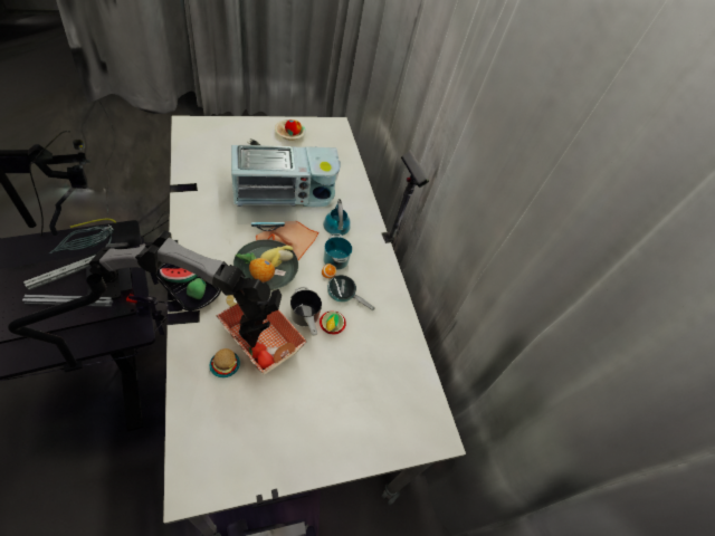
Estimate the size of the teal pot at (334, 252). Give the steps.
Actual size ≈ 13.0 cm
Opposite edges: (332, 265), (342, 236)
Size in pixels = √((342 − 332)² + (265 − 236)²) = 31 px
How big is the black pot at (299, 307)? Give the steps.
Actual size ≈ 14.7 cm
Opposite edges: (306, 287), (306, 327)
Size in pixels = 327 − 287 = 40 px
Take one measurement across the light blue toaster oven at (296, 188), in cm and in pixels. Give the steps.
Actual size ≈ 46.6 cm
Opposite edges: (232, 187), (335, 189)
Size in pixels = √((335 − 232)² + (189 − 187)²) = 103 px
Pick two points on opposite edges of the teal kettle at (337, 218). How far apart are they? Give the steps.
Actual size ≈ 12.7 cm
Opposite edges: (322, 226), (347, 214)
Size in pixels = √((347 − 322)² + (226 − 214)²) = 28 px
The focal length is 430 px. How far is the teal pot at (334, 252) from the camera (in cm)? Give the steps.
Depth = focal length × actual size / size in pixels = 430 × 13.0 / 31 = 180.3 cm
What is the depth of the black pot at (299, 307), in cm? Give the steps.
Depth = focal length × actual size / size in pixels = 430 × 14.7 / 40 = 158.0 cm
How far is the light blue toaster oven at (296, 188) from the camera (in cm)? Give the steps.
Depth = focal length × actual size / size in pixels = 430 × 46.6 / 103 = 194.5 cm
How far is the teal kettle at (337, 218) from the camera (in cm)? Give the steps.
Depth = focal length × actual size / size in pixels = 430 × 12.7 / 28 = 195.0 cm
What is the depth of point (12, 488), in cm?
180.0
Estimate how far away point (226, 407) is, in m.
1.37
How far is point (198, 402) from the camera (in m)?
1.37
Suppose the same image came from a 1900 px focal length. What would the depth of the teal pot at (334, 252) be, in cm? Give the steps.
Depth = focal length × actual size / size in pixels = 1900 × 13.0 / 31 = 796.8 cm
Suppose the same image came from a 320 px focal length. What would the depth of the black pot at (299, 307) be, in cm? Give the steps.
Depth = focal length × actual size / size in pixels = 320 × 14.7 / 40 = 117.6 cm
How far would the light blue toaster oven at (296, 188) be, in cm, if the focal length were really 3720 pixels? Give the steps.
Depth = focal length × actual size / size in pixels = 3720 × 46.6 / 103 = 1683.0 cm
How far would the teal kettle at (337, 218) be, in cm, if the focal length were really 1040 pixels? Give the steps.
Depth = focal length × actual size / size in pixels = 1040 × 12.7 / 28 = 471.7 cm
